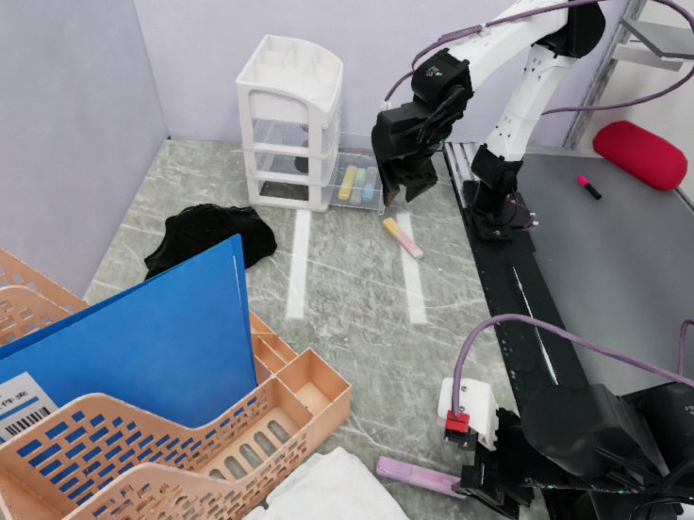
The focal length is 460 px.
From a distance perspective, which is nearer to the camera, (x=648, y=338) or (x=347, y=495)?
(x=347, y=495)

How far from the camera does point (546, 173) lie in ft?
3.68

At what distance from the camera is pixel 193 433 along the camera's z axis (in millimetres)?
522

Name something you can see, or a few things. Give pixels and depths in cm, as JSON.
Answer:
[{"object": "orange file organizer", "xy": [21, 486], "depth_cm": 36.6}, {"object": "drawer box", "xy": [270, 133], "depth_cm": 86.7}, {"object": "highlighter", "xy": [438, 485], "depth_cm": 57.9}, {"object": "red case", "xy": [617, 139], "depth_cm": 115.0}]

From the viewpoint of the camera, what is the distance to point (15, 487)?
35.6 centimetres

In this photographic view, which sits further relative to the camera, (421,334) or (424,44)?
(424,44)

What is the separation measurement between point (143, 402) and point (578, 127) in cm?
116.0

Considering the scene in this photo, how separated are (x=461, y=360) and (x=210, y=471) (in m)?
0.38

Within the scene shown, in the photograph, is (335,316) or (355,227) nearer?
(335,316)

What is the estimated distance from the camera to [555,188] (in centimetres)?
107.9

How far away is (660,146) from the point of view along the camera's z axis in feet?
3.54

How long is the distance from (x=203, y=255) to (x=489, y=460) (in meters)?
0.33

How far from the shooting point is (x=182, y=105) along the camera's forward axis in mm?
1130

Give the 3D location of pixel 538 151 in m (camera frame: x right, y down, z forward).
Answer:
(0.502, -0.285, 1.194)

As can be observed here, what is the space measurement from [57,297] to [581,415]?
1.957 ft

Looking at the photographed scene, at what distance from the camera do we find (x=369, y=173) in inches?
40.84

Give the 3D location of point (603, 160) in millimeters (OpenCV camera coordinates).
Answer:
(664, -258, 1182)

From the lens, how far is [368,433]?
0.64m
